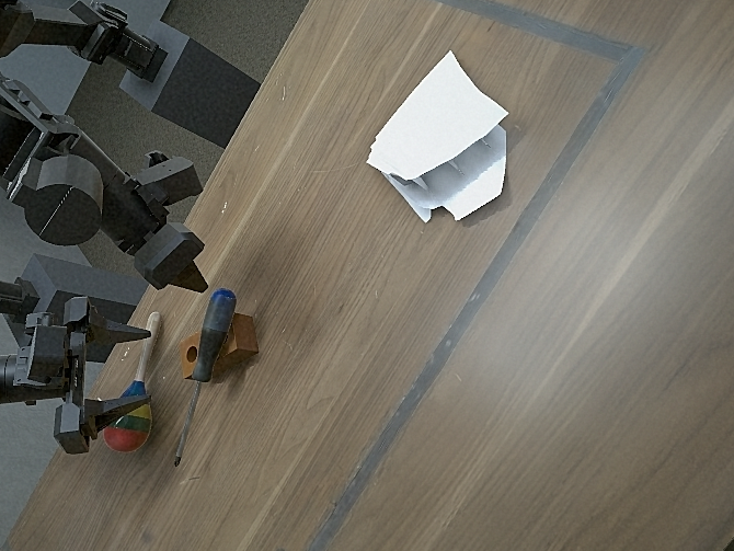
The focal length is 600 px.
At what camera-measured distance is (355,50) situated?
2.463 feet

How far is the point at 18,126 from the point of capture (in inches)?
19.83

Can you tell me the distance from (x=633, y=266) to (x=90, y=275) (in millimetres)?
1041

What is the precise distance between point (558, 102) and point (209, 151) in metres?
1.964

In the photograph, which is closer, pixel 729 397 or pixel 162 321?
pixel 729 397

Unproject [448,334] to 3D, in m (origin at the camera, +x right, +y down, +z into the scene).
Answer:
(0.081, 0.058, 0.590)

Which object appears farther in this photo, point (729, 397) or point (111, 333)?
point (111, 333)

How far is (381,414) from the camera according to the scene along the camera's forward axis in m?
0.614

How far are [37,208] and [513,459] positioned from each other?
17.77 inches

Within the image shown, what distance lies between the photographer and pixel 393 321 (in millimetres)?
630

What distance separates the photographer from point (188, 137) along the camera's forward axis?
8.012 feet

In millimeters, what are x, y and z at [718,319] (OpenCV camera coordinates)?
(269, 34, 461)

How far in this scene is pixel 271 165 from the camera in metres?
0.796

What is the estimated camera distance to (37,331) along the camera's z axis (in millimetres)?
655

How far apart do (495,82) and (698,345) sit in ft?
1.062

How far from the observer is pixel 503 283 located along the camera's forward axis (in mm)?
569

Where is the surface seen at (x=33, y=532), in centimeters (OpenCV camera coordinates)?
(-52.4, 40.4, 93.1)

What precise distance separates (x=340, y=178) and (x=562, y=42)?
0.283 m

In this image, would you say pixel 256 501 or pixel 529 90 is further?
pixel 256 501

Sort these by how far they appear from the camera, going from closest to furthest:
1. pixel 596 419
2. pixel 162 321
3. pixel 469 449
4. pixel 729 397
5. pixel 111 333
pixel 729 397
pixel 596 419
pixel 469 449
pixel 111 333
pixel 162 321

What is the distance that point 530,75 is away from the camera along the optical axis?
60.0 cm

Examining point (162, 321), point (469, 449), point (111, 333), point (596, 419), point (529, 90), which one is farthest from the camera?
point (162, 321)

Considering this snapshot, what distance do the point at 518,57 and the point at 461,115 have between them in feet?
0.295
